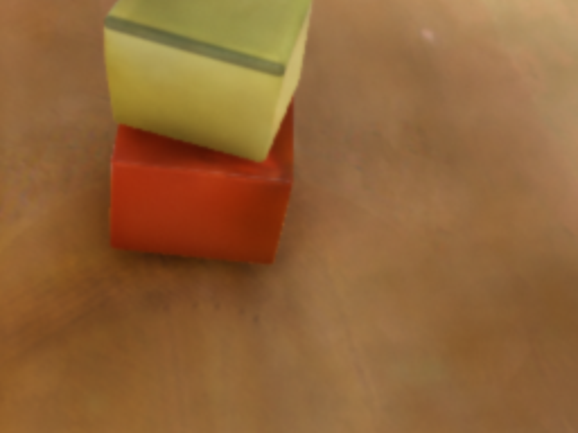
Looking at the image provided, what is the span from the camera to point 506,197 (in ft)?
0.727

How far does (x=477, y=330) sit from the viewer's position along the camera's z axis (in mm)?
194

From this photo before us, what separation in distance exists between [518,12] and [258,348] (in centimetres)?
15.9

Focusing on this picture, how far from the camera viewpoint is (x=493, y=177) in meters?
0.226

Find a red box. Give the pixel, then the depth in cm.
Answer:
(156, 183), 17.5 cm

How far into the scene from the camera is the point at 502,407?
183mm

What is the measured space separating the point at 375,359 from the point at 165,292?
0.048 m

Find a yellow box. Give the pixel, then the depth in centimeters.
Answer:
[172,52], 15.3 centimeters

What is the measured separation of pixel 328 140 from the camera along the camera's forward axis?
8.83 inches

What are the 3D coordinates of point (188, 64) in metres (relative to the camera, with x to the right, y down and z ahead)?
(-0.018, -0.028, 0.154)

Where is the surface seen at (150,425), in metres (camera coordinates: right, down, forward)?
(-0.026, 0.040, 0.169)

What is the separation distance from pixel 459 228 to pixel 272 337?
5.9 centimetres

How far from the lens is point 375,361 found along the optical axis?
18.5 centimetres

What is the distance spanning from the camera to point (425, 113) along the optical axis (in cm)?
23.7

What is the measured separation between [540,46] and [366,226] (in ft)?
0.339

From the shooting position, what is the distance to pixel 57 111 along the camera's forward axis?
21.6 cm
